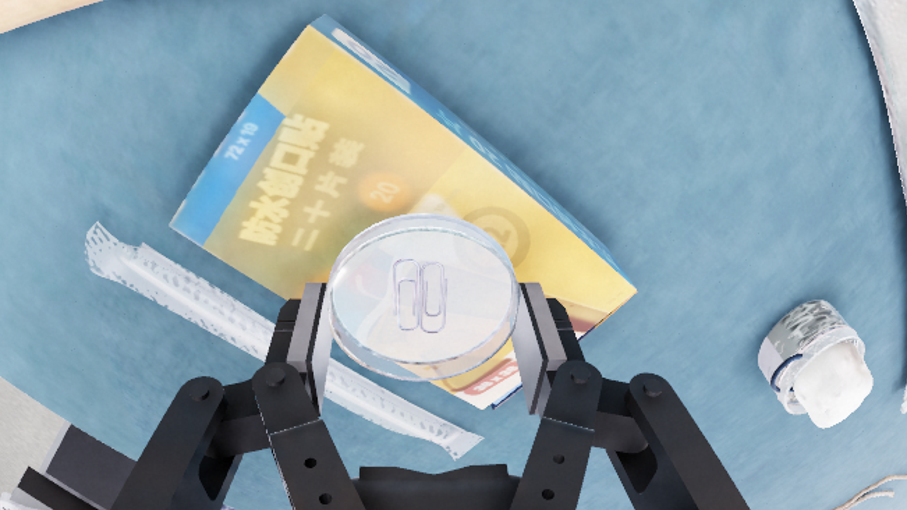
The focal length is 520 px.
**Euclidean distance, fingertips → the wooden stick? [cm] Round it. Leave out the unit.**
18

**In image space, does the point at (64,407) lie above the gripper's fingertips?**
no

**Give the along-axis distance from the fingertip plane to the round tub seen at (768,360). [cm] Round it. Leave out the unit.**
4

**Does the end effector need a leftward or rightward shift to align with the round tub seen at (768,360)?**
right

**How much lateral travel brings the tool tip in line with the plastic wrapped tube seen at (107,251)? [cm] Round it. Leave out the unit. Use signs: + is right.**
-13

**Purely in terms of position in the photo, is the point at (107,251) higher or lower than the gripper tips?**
higher

